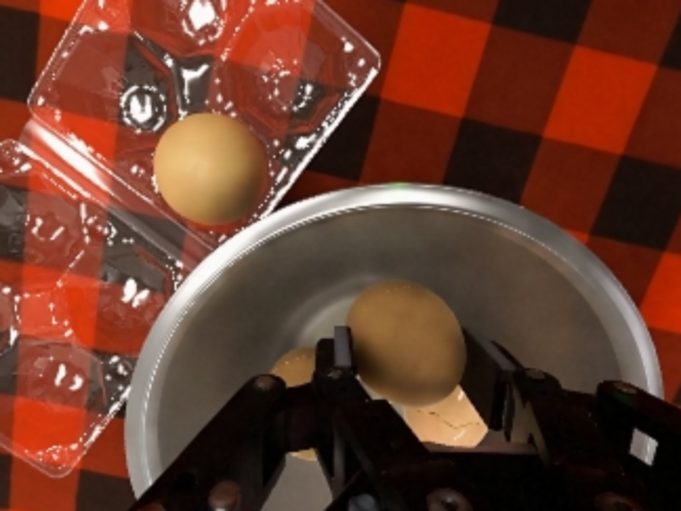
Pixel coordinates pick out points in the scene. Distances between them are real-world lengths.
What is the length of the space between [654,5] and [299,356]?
0.224 metres

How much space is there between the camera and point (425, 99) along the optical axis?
7.88 inches

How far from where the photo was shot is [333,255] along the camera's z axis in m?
0.188

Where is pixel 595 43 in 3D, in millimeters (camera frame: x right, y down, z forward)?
(112, -95, 203)

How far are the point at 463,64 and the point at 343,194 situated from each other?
111 millimetres

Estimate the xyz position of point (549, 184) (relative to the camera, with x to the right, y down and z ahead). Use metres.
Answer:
(0.099, -0.033, 0.213)

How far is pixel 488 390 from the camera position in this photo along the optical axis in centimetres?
13.2

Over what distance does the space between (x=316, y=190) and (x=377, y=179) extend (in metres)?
0.031

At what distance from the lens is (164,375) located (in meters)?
0.140

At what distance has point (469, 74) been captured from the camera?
200 millimetres

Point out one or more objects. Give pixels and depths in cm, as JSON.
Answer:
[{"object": "egg", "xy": [410, 318], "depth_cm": 13.9}]

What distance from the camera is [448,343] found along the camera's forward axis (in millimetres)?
136

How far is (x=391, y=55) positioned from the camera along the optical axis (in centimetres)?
19.5

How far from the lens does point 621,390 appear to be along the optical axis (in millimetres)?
113
